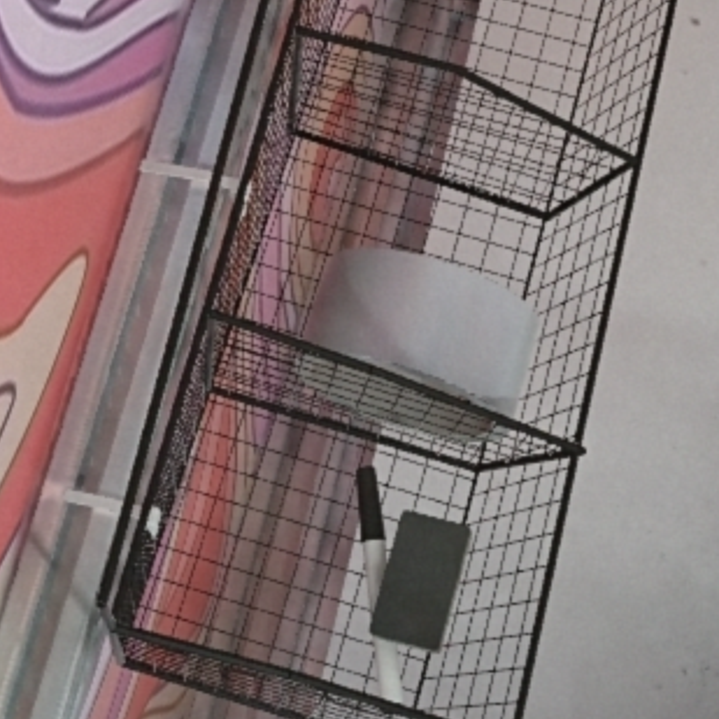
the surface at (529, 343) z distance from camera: 30.1 inches.
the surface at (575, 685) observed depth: 41.1 inches.
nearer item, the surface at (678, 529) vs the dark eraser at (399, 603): The dark eraser at (399, 603).
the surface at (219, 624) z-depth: 43.7 inches.
